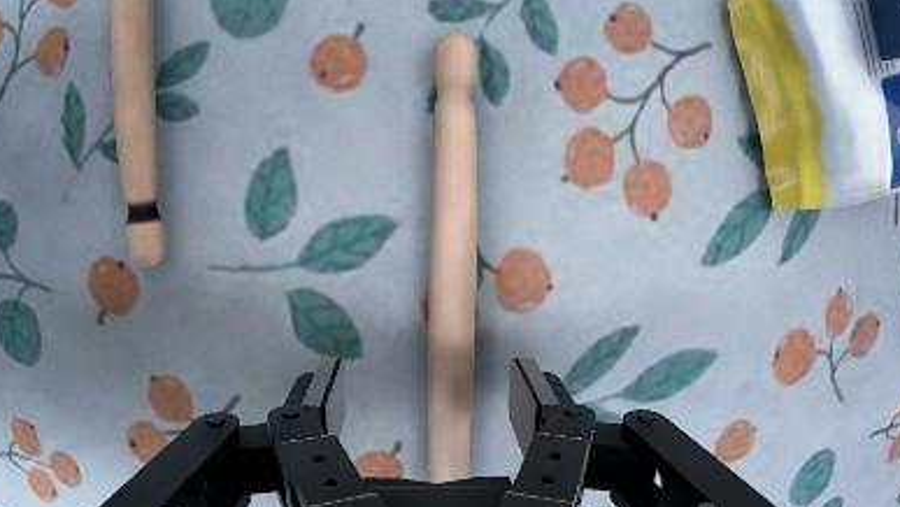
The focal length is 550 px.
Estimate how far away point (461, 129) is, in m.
0.18
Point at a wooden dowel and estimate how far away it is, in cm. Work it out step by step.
Location: (454, 354)
Opposite edges: (430, 257), (476, 258)
Span in the image = sqrt((476 - 430)^2 + (258 - 257)^2) = 46 px
Actual span: about 1.6 cm
Distance from the camera = focal length * actual span / span in the image = 550 * 1.6 / 46 = 19.1 cm
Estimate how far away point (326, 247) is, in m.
0.20
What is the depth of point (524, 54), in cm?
18.7
